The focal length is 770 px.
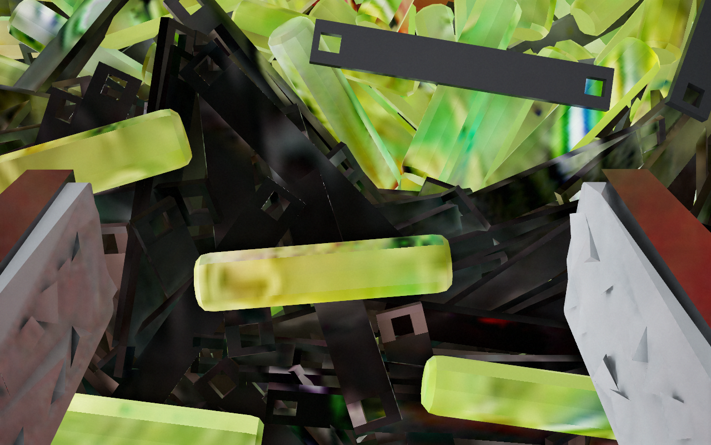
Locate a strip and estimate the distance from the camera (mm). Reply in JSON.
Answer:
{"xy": [461, 65], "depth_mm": 134}

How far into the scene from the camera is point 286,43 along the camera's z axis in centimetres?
13.3

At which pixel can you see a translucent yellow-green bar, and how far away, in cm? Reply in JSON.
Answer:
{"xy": [395, 268], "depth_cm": 11.2}

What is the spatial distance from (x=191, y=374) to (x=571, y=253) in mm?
72

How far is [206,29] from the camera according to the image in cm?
13.8

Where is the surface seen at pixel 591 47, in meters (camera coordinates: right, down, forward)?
(0.052, -0.038, 0.169)

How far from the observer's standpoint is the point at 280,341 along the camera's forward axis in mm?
124

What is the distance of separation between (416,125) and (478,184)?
2.2 cm

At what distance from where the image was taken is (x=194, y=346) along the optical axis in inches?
4.84

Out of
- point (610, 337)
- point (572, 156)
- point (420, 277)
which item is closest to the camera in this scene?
point (610, 337)

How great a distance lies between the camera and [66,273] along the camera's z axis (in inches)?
2.54

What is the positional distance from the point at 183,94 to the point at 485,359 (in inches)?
2.61

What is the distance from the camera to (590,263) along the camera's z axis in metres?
0.068

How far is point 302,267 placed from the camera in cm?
11.3

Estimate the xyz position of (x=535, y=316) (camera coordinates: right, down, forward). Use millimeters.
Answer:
(31, 16, 131)

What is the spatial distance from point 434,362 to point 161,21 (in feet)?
0.225

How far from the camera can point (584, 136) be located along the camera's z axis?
13.9 centimetres

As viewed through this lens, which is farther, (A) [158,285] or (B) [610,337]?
(A) [158,285]

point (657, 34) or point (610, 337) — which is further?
point (657, 34)
